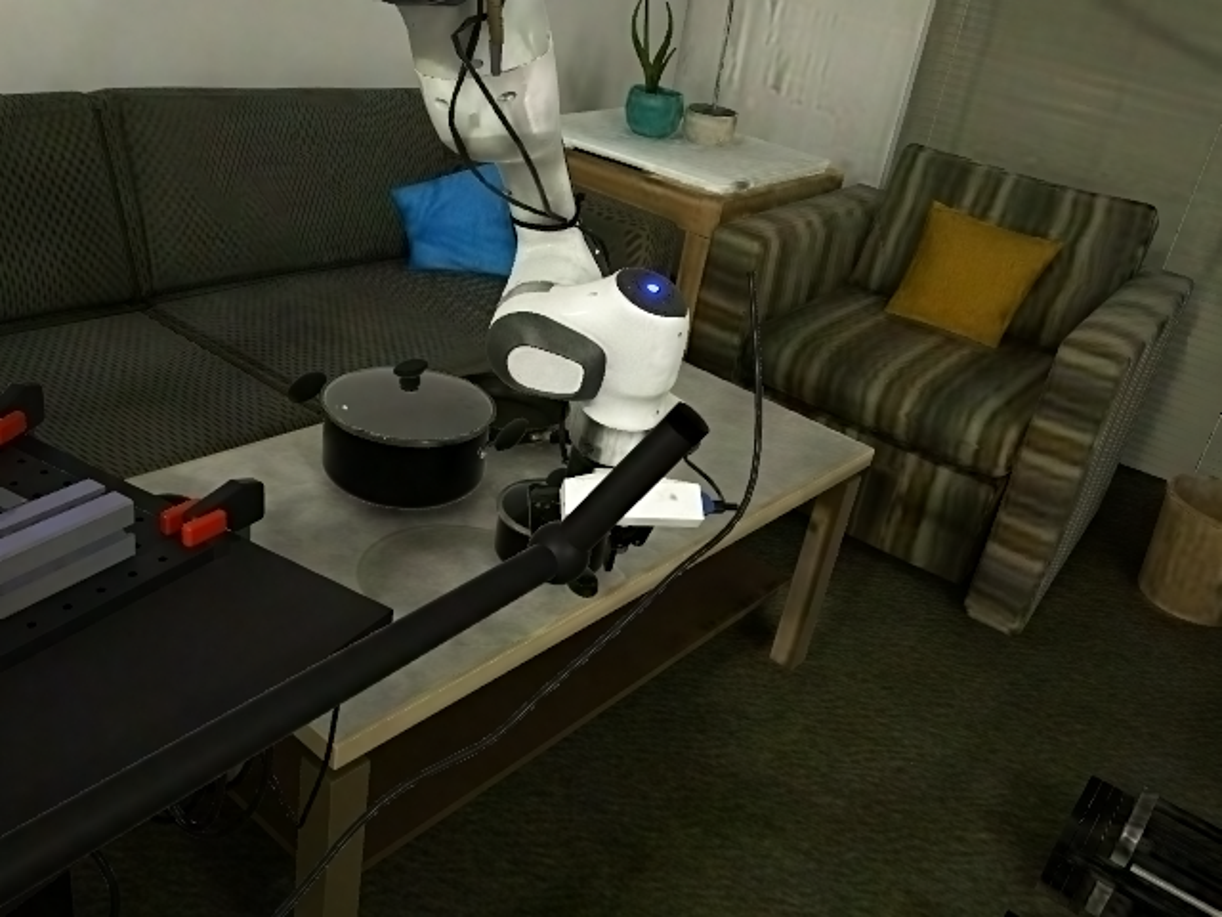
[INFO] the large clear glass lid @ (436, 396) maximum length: 0.23m.
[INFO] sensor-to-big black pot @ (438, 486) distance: 1.44m.
